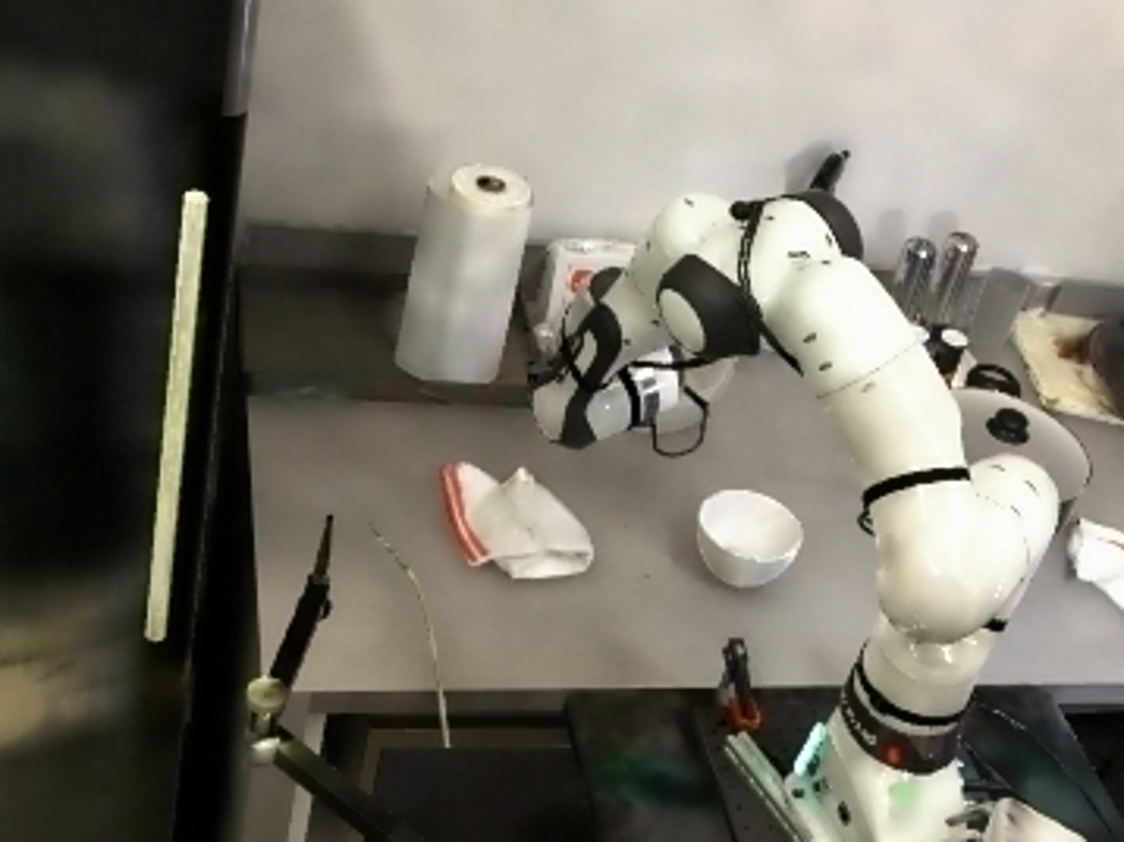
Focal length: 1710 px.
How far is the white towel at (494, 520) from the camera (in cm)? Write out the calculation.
Real span ≈ 15.4 cm
Opposite edges: (452, 524), (570, 514)
Apparent span = √((570 − 452)² + (524 − 514)²) = 118 px
Depth = focal length × real span / apparent span = 1710 × 15.4 / 118 = 223.2 cm
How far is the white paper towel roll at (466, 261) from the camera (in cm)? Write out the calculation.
Real span ≈ 29.4 cm
Opposite edges: (443, 379), (486, 165)
Apparent span = √((486 − 443)² + (379 − 165)²) = 218 px
Depth = focal length × real span / apparent span = 1710 × 29.4 / 218 = 230.6 cm
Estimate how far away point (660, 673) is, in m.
1.969
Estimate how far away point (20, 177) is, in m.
1.483
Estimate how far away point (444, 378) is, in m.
2.316
